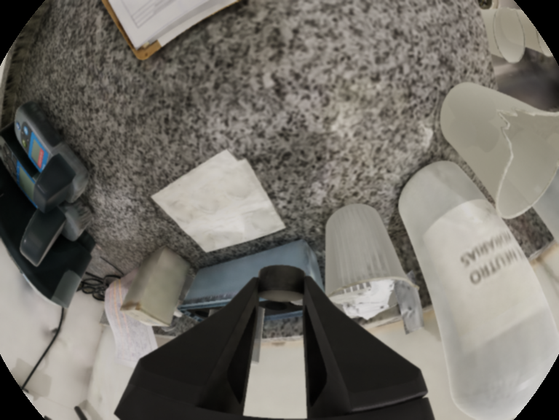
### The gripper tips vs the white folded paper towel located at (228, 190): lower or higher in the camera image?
lower

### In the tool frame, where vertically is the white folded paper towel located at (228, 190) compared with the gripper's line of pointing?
up: 15 millimetres

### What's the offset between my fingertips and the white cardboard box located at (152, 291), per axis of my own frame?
left: 166 millimetres / down: 108 millimetres / forward: 80 millimetres

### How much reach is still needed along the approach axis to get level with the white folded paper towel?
approximately 108 millimetres

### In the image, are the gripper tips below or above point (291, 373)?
above

